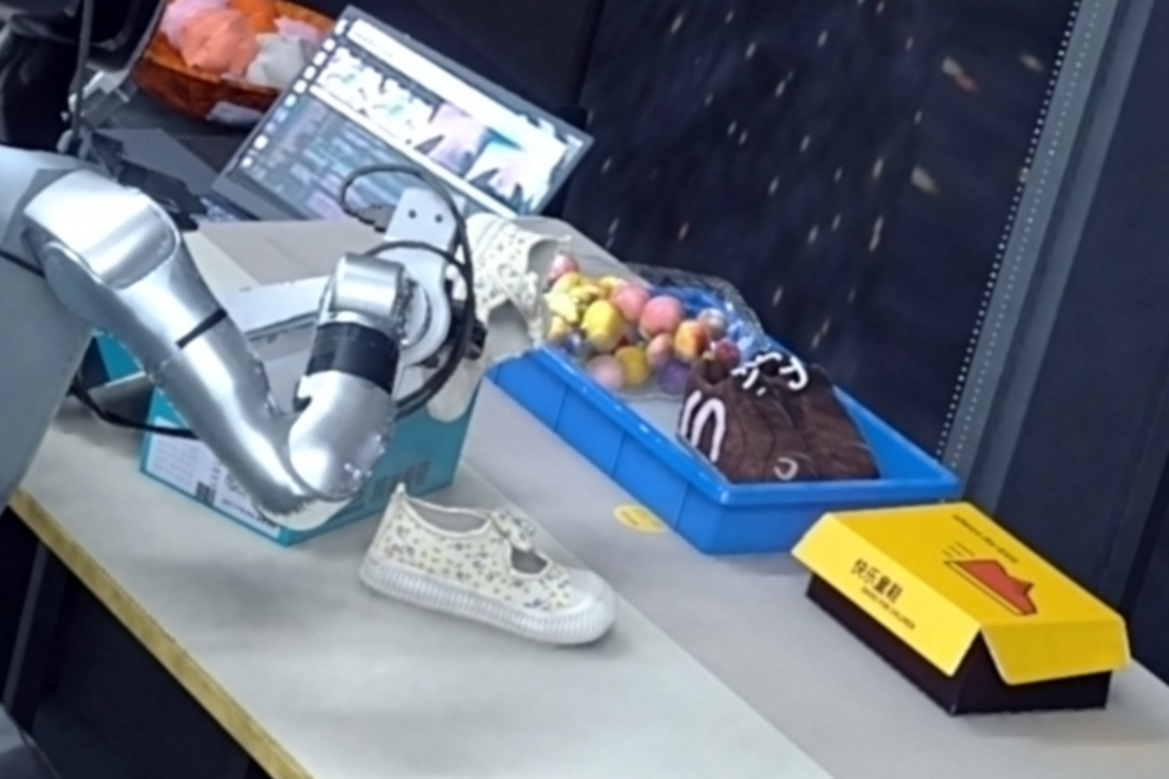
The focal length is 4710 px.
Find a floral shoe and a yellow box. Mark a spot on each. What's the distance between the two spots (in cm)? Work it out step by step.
Floral shoe: at (543, 597), depth ≈ 338.4 cm
Yellow box: at (965, 631), depth ≈ 343.3 cm
Difference across the image ≈ 30.6 cm
Depth difference = 343.3 - 338.4 = 4.9 cm
Total distance = √(difference across the image² + depth difference²) = √(30.6² + 4.9²) = 31.0 cm
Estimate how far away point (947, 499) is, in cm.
416.7
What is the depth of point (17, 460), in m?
3.185
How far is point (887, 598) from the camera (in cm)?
349.0
